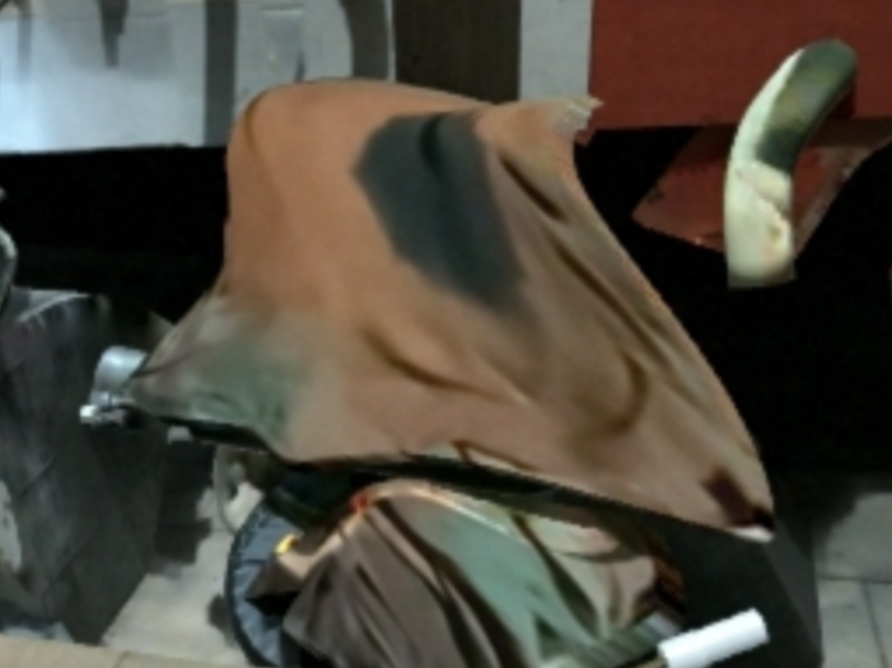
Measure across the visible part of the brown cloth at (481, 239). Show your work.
True span: about 18.4 cm
Opposite edges: (448, 464), (502, 105)
Span in the image = sqrt((502 - 448)^2 + (464 - 105)^2) = 363 px
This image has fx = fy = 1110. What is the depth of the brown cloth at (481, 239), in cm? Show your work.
Distance from the camera = focal length * true span / span in the image = 1110 * 18.4 / 363 = 56.3 cm
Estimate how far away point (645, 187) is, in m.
1.303
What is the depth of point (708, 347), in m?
1.225
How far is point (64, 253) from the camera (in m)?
1.472
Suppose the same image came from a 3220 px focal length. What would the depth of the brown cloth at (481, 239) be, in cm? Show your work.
Distance from the camera = focal length * true span / span in the image = 3220 * 18.4 / 363 = 163.2 cm
